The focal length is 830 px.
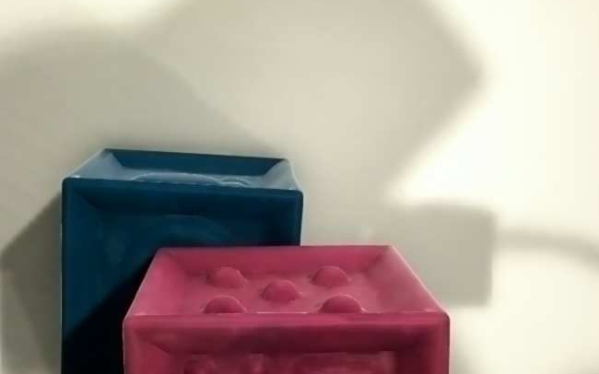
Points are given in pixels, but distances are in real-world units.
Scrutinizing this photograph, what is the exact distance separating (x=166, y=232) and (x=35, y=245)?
7.0 centimetres

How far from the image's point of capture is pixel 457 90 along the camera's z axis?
0.238 metres

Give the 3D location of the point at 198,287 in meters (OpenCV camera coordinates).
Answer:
(-0.020, 0.020, 0.165)

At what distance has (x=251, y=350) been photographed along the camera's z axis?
0.446 ft

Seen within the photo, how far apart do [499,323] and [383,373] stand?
120 mm

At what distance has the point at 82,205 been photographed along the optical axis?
0.599ft

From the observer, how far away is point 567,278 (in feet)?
0.819

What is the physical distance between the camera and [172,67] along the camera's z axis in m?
0.231

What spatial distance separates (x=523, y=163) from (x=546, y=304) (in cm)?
4.3

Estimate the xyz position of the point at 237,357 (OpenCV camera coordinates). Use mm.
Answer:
(-10, 29, 137)

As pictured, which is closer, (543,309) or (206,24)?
(206,24)

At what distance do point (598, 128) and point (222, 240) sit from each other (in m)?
0.119

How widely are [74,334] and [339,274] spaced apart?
0.065 m

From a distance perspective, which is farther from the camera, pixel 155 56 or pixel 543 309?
pixel 543 309

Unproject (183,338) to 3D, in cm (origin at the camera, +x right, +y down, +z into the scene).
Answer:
(-1.9, 2.5, 13.3)

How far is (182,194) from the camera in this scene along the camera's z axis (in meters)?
0.182

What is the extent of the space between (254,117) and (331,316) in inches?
4.35

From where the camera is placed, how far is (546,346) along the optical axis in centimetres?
25.3

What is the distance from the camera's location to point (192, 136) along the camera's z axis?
9.23 inches

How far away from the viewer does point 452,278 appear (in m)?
0.247
